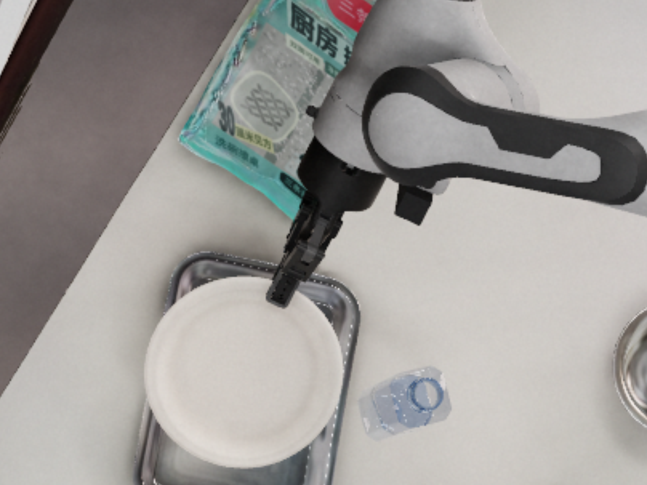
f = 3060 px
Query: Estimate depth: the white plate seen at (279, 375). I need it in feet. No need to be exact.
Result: Approximately 9 ft
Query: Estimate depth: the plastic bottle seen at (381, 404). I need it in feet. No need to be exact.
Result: Approximately 9 ft
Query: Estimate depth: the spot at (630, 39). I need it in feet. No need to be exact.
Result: Approximately 10 ft
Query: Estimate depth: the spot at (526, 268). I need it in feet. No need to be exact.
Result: Approximately 10 ft
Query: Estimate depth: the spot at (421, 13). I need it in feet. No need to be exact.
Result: Approximately 9 ft
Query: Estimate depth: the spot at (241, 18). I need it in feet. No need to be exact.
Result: Approximately 10 ft
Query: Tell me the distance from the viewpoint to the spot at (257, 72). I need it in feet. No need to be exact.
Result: Approximately 10 ft
